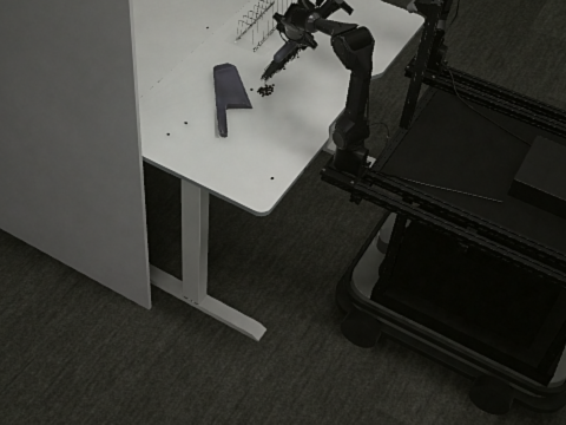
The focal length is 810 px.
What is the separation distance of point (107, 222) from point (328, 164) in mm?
809

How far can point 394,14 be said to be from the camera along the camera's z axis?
305.7cm

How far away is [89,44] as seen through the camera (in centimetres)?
217.2

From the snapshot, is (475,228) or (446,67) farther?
(446,67)

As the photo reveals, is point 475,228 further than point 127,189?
No

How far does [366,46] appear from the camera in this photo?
7.068 ft

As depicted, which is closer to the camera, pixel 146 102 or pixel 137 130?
pixel 137 130

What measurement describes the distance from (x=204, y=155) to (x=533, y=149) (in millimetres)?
1002

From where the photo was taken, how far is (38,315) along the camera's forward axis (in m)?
2.903

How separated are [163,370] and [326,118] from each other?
1.032 m

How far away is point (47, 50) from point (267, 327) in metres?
1.270

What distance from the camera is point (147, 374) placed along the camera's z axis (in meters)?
2.782

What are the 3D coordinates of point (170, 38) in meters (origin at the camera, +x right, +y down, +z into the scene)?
(-0.399, -0.616, 2.849)

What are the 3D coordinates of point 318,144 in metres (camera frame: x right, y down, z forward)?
(0.112, -0.212, 2.541)

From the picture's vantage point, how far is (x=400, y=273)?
2768mm

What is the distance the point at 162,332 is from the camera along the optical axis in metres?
2.903

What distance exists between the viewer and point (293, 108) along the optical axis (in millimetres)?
2649
